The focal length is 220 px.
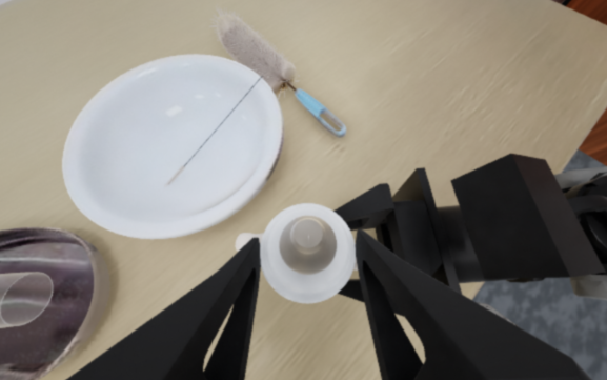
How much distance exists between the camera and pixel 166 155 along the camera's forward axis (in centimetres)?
25.6

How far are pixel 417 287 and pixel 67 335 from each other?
29.5 cm

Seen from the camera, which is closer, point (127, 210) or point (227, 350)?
point (227, 350)

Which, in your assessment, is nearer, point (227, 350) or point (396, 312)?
point (227, 350)

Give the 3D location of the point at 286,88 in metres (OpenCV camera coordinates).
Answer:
(-0.022, -0.134, 0.292)

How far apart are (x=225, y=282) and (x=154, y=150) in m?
0.251

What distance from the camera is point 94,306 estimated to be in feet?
0.601

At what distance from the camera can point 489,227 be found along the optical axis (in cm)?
8.2

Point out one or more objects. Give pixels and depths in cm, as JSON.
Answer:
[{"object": "bottle brush", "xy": [268, 65], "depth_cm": 26.8}, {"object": "white round dish", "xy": [116, 180], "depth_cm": 21.7}]

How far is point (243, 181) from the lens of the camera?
23.9cm

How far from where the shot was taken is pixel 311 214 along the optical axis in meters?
0.102

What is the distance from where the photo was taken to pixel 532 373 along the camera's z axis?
3.5 cm

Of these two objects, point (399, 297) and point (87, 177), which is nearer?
point (399, 297)

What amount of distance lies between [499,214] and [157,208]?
26.0cm

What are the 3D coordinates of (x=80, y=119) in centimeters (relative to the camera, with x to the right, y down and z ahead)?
(-21.3, -6.7, 21.1)

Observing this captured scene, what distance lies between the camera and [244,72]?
23.1 cm

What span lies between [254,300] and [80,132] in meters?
0.240

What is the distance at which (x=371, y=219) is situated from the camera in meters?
0.166
